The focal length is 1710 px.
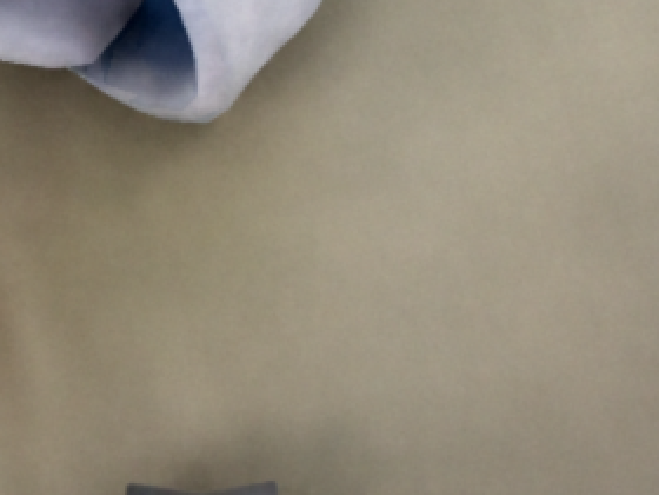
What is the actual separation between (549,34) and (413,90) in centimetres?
1.3

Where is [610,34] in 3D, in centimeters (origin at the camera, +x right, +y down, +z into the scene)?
(2.3, -1.8, 14.6)

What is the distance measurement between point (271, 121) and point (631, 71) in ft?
0.10

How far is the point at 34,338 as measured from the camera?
0.13 meters

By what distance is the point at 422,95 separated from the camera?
0.14 m

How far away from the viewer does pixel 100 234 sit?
0.14 metres

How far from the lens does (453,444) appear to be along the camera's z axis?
0.13m

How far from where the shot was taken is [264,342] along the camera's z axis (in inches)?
5.22

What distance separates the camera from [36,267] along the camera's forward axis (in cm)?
13.4

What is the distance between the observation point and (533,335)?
0.441ft

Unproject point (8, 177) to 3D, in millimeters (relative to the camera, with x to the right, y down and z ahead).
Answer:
(-26, -6, 137)

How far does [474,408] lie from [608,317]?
0.043ft

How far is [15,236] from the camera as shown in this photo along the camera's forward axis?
0.14m

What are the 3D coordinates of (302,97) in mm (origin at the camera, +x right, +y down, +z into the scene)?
(-2, -12, 142)

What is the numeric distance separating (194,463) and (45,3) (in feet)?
0.12

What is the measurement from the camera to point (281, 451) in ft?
0.42
